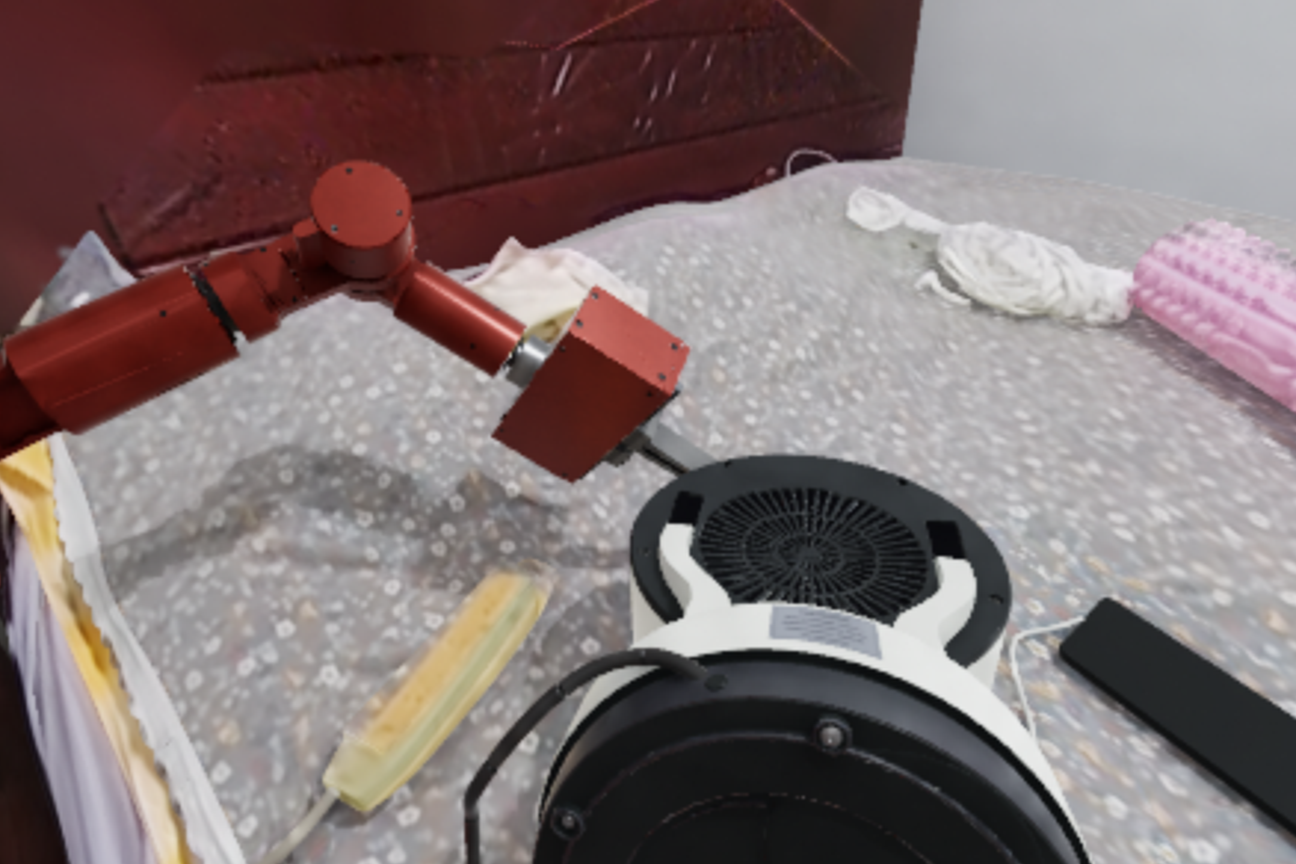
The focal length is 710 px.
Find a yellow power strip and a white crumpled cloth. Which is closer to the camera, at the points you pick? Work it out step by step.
Yellow power strip: pixel (403, 726), depth ≈ 41.8 cm
White crumpled cloth: pixel (974, 247), depth ≈ 95.3 cm
Depths: 41.8 < 95.3
Closer: yellow power strip
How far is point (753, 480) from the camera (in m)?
0.464
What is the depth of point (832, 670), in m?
0.236
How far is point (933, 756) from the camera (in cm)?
21.4
